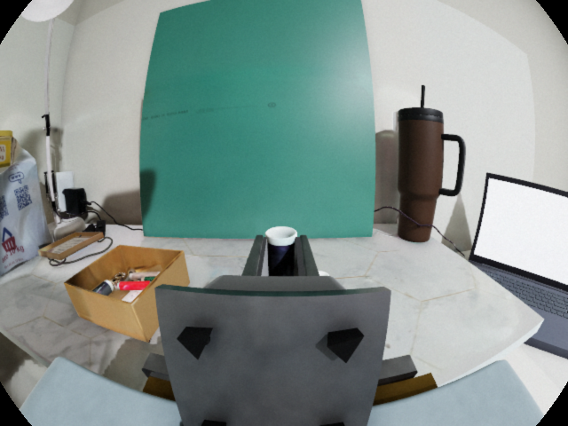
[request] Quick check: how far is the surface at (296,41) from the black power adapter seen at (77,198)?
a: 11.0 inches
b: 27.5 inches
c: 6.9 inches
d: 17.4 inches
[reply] b
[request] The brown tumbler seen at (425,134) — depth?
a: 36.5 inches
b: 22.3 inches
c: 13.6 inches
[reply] c
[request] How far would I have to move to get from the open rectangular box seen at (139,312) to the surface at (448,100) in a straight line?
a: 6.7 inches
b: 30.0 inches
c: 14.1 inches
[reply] b
